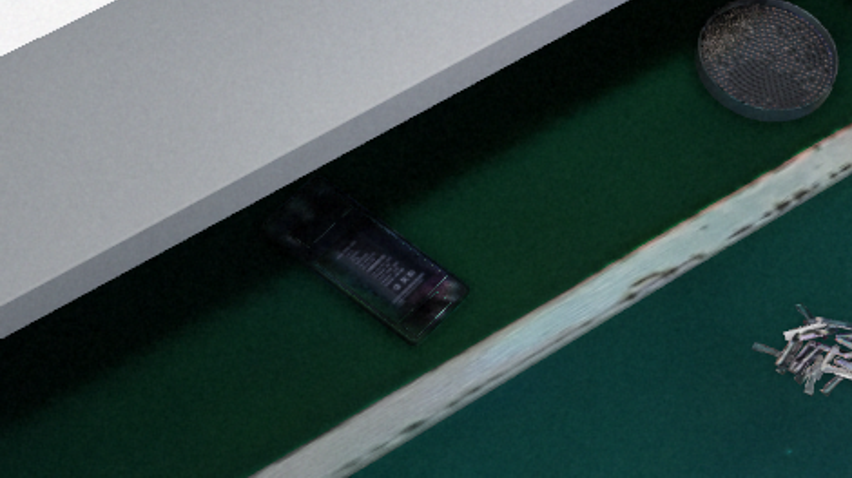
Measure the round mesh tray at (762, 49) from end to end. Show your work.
Actual size ≈ 12.0 cm
Edge pixels: (698, 36), (833, 81)
Apparent size = √((833 − 698)² + (81 − 36)²) = 142 px
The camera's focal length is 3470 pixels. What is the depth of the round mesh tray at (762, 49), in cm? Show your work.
Distance = focal length × actual size ÷ apparent size = 3470 × 12.0 ÷ 142 = 293.2 cm
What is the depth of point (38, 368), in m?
2.618
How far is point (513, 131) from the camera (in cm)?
283.2
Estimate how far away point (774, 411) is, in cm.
271.9
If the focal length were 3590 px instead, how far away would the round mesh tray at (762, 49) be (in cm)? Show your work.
Distance = focal length × actual size ÷ apparent size = 3590 × 12.0 ÷ 142 = 303.4 cm
